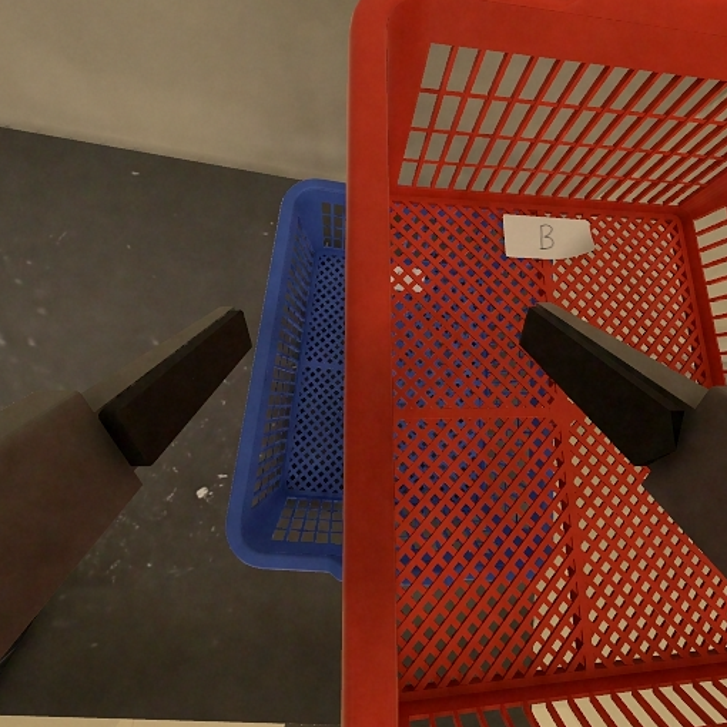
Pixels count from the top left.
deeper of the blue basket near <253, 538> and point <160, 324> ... point <160, 324>
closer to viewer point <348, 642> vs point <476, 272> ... point <348, 642>
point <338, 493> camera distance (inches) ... 12.3
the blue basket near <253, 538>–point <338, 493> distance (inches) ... 4.0
